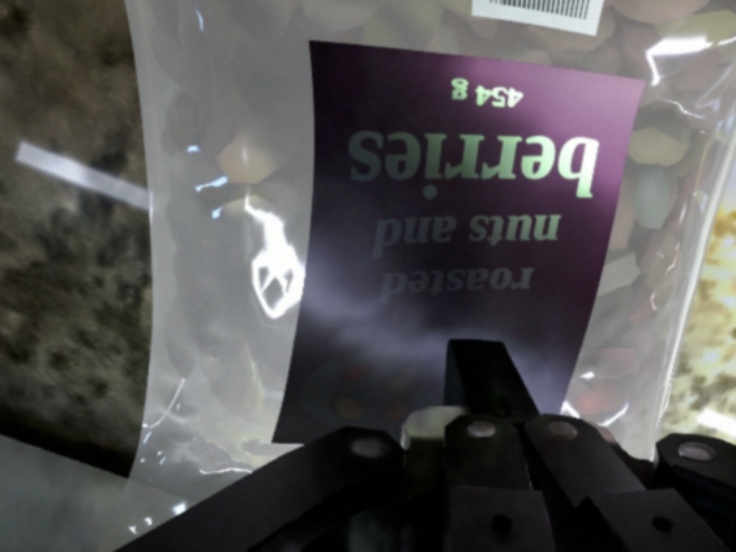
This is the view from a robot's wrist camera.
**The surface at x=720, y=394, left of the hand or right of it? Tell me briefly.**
Right!

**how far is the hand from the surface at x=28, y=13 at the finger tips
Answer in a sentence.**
The fingertips are 13.6 centimeters from the surface at x=28, y=13.

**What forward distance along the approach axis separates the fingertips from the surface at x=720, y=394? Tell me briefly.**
8.4 centimeters more.

